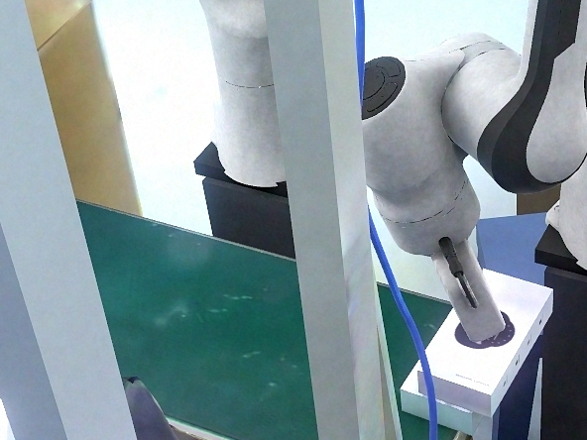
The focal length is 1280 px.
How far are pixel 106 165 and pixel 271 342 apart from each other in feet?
3.467

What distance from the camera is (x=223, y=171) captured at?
1635 millimetres

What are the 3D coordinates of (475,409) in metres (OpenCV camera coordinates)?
(0.179, 0.187, 1.263)

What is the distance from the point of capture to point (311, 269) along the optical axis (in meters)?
1.012

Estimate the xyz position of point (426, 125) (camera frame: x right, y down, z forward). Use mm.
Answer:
(114, -81, 1100)

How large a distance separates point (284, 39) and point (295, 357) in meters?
0.590

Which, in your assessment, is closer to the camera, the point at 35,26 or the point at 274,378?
the point at 274,378

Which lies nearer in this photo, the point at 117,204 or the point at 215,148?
the point at 215,148

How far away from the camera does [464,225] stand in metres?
1.169

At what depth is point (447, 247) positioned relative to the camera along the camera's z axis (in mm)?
1155

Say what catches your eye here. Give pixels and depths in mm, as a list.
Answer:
- pale grey upright post [322,224]: 972 mm

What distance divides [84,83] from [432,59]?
1.260 m

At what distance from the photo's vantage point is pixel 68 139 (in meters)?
2.264

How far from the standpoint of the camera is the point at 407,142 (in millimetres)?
1093

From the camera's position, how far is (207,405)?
1357mm

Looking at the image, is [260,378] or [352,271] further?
[260,378]

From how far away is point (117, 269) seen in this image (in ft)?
5.044

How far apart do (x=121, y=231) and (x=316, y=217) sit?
661 mm
